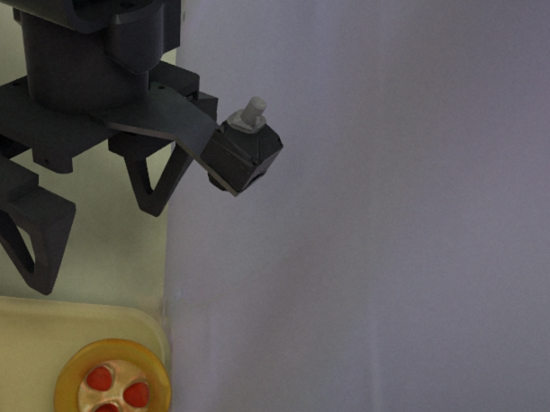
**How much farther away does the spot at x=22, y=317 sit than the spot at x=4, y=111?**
about 138 mm

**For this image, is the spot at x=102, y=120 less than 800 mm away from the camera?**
yep

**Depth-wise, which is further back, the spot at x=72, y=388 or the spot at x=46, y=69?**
the spot at x=72, y=388

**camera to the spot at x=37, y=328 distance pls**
about 471 mm

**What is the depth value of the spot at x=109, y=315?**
about 483 mm

